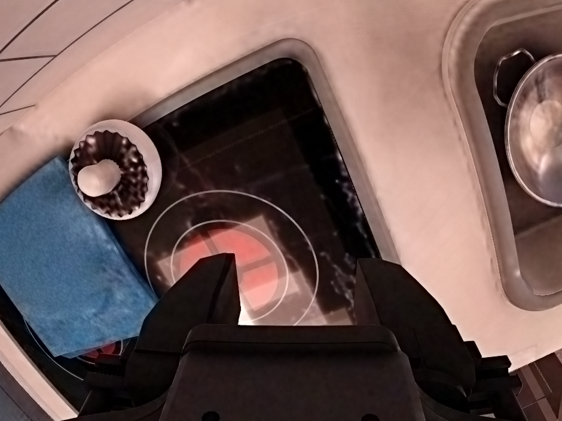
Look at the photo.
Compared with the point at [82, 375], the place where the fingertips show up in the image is higher.
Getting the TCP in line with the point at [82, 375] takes 162 millimeters to the left and 128 millimeters down.
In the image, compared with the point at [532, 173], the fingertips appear lower.
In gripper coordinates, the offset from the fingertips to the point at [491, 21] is 84 millimeters to the right, 91 millimeters up and 65 millimeters forward.
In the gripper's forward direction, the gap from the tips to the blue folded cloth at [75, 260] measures 59 millimeters.
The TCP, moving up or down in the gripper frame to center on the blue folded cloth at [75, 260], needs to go 25 millimeters down.
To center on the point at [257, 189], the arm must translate left.
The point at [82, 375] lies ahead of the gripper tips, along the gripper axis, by 67 millimeters.
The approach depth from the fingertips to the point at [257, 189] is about 66 millimeters.
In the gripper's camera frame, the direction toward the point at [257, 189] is up.
